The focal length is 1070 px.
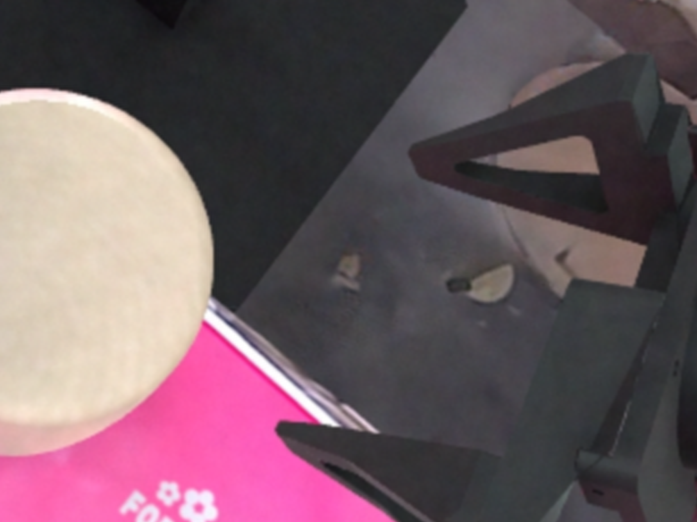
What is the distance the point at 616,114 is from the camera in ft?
0.985

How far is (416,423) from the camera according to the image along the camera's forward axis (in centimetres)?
133.5

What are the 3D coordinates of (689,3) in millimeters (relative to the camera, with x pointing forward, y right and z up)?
(1513, 454, 350)

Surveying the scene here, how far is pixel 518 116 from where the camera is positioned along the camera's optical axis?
0.319 meters

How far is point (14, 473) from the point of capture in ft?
1.627

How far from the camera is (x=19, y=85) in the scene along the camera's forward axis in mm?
1003

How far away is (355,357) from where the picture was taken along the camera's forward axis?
1331 millimetres

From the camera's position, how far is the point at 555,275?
1.468 m

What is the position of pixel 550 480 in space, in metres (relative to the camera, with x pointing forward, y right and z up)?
(0.243, 0.043, -0.048)

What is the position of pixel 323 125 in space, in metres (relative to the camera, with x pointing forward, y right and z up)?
(1.125, -0.028, 0.142)

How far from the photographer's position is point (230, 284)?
3.357 feet

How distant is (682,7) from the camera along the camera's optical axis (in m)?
1.504

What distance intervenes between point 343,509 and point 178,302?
0.189m
